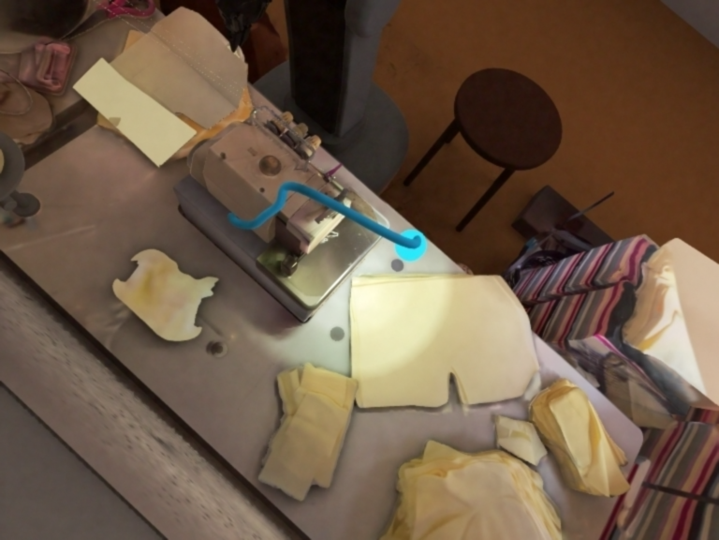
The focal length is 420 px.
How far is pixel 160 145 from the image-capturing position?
0.770 meters

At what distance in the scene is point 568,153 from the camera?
76.54 inches

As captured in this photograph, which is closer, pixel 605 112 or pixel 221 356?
pixel 221 356

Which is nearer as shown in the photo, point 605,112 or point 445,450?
point 445,450

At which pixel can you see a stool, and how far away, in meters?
(519,127), 1.327 meters

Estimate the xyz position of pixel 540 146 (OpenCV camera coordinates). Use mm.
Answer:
(570, -387, 1322)

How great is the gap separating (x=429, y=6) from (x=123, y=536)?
7.651 feet

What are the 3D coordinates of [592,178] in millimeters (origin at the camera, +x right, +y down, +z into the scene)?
(1067, -419, 1928)

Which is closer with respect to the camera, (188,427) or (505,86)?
(188,427)

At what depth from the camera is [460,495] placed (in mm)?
643

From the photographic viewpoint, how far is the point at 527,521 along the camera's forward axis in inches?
25.63

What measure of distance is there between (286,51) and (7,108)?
1263mm

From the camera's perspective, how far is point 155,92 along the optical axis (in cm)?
79.0

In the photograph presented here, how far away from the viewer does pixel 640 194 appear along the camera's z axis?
6.441ft

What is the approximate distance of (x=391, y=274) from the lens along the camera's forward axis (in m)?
0.816

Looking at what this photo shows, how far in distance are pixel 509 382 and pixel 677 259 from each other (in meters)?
0.526

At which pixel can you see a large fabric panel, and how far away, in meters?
(491, 344), 0.809 meters

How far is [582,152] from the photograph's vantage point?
6.446 feet

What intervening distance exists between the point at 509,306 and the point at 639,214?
1499 millimetres
